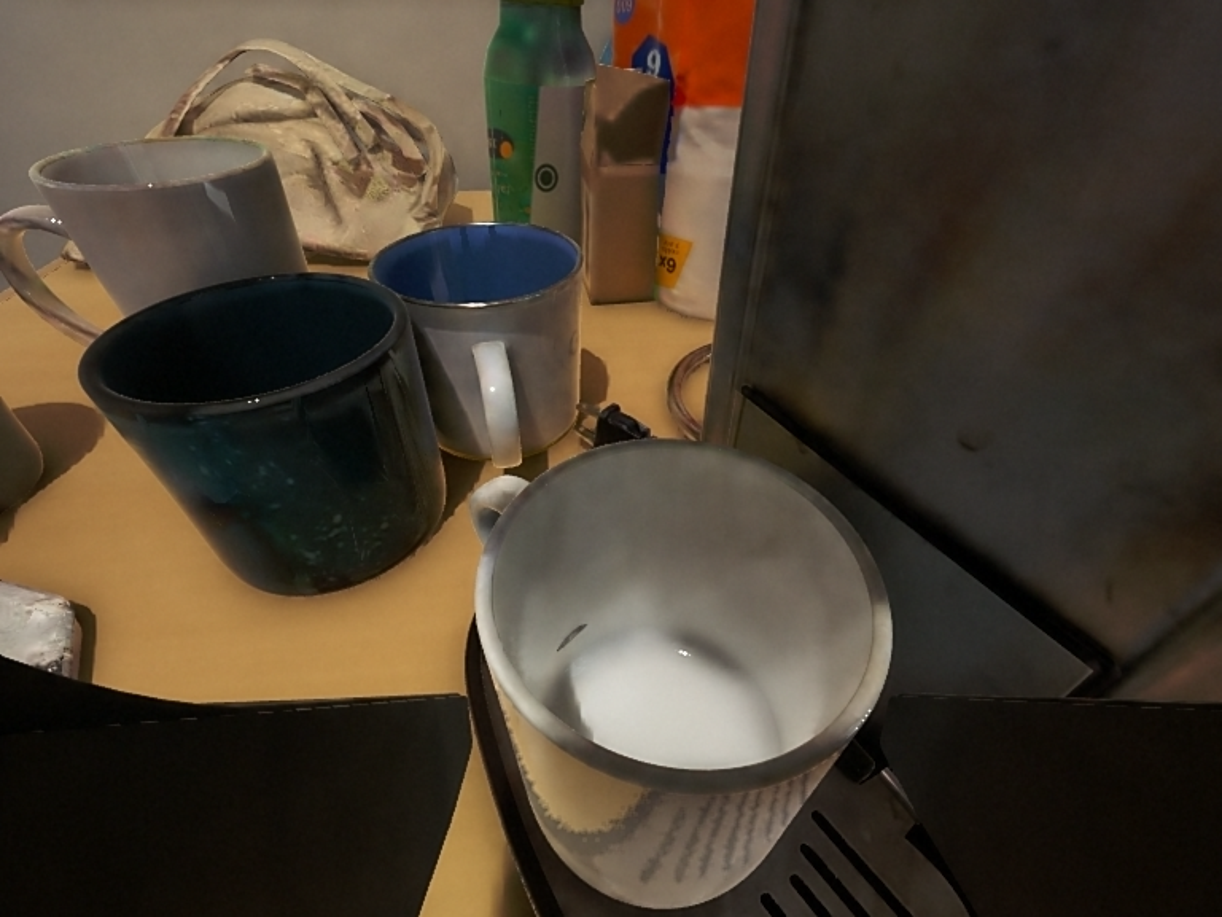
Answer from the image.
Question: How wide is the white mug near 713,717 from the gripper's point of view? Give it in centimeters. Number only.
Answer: 7.0

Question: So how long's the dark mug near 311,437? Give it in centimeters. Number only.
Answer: 13.0

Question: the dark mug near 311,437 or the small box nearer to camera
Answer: dark mug

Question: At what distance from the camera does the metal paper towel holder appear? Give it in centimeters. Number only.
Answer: 32.9

